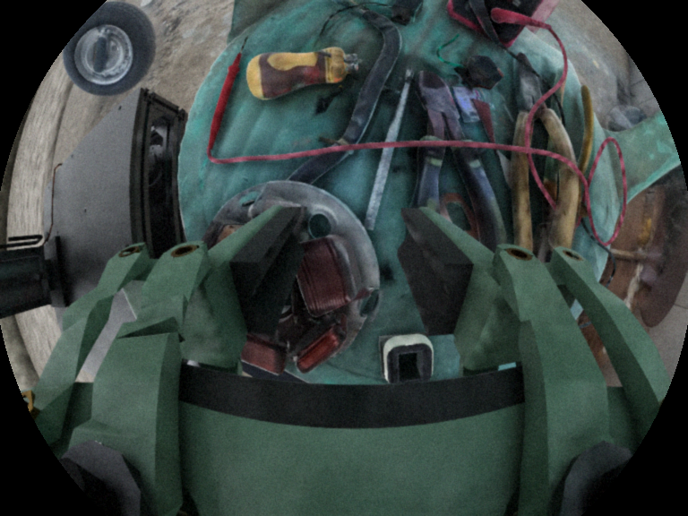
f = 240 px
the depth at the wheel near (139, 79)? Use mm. 514
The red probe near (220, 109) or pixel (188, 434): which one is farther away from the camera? red probe near (220, 109)
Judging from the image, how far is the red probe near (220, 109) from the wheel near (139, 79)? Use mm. 1008
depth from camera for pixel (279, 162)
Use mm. 147
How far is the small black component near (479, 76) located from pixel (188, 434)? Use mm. 202
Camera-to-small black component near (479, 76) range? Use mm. 113
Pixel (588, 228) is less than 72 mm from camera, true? no
